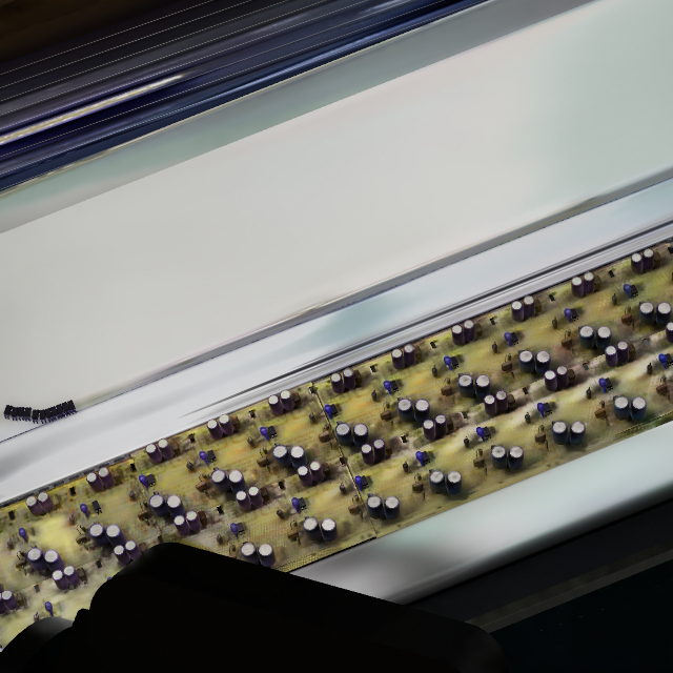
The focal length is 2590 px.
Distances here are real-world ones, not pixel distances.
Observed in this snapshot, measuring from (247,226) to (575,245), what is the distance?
26.8 centimetres

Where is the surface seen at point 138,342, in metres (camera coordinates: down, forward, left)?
(0.005, 2.075, 0.159)

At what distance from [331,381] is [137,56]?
346mm

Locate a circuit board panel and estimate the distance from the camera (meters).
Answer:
[624, 302], 2.037 meters

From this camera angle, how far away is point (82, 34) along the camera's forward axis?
2193 mm

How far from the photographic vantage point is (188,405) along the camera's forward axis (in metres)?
2.044

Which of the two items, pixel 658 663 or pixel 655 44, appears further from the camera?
pixel 658 663

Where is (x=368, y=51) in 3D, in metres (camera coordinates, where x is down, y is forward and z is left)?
(-0.233, 2.115, -0.026)

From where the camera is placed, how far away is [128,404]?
2052 mm

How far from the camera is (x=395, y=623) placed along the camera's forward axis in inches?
38.83

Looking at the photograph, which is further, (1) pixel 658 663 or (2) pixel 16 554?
(1) pixel 658 663

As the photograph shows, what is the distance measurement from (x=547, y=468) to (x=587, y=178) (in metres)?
0.258

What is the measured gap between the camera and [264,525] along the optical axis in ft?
6.525

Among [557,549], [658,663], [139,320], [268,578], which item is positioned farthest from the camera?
[658,663]

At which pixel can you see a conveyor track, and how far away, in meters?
(170,408), 2.045 meters

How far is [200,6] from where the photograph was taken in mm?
2184

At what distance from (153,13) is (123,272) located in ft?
0.771

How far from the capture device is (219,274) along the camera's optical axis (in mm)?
2095

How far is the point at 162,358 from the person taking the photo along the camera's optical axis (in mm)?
2066
